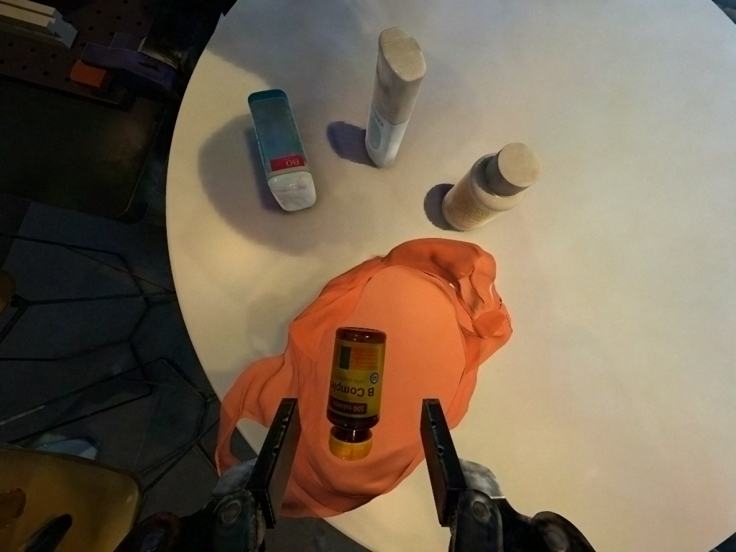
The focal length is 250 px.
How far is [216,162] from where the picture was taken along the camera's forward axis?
0.278m

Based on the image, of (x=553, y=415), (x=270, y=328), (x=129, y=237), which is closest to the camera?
(x=270, y=328)

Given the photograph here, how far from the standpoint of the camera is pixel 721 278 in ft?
1.082

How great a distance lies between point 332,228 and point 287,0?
0.300 metres

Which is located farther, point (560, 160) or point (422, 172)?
point (560, 160)

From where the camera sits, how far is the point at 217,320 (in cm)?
25.7

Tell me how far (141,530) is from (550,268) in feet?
1.243

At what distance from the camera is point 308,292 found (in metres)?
0.271

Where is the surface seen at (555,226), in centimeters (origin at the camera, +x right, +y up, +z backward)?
(23.6, 6.3, -31.3)

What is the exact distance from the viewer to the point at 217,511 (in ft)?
0.237

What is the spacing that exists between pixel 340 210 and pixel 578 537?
0.277 metres

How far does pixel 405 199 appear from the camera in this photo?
0.972ft

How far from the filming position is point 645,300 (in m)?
0.313

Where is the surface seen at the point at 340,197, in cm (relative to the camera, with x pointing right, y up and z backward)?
(-3.2, 9.1, -28.8)

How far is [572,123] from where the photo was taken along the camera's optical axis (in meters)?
0.336

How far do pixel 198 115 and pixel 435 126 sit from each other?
0.280 m
